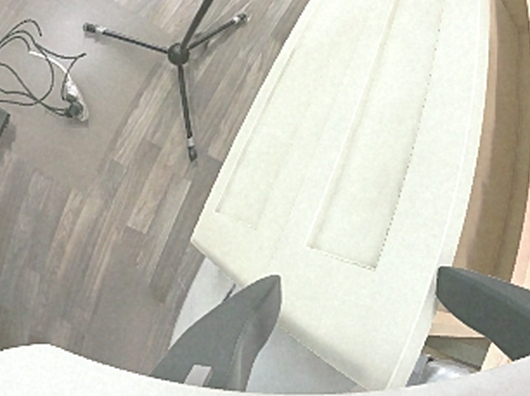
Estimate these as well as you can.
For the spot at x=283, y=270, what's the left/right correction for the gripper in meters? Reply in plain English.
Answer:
About 0.05 metres to the left.
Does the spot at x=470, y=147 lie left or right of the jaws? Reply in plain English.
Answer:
For the spot at x=470, y=147, it's right.
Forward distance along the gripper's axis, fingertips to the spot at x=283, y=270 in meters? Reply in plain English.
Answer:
0.10 metres along the approach axis.
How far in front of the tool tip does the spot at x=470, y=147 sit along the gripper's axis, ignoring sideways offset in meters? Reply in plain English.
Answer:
Approx. 0.02 metres.
